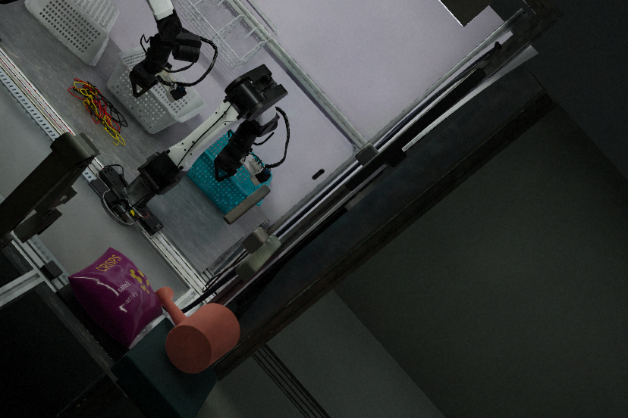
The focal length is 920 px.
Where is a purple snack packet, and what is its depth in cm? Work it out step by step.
Position in the image: (129, 310)
Edges: (89, 265), (146, 325)
Apparent span = sqrt((146 - 89)^2 + (325 - 265)^2) = 83 px
Physical span ≈ 16.1 cm
Depth = focal length * physical span / apparent span = 920 * 16.1 / 83 = 178.5 cm
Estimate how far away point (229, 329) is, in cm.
180.5
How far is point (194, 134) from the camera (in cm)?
218.1
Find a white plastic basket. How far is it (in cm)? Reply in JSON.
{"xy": [98, 15], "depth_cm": 270.3}
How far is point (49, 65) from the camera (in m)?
2.45
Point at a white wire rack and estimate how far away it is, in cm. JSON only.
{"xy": [217, 33], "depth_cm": 274.8}
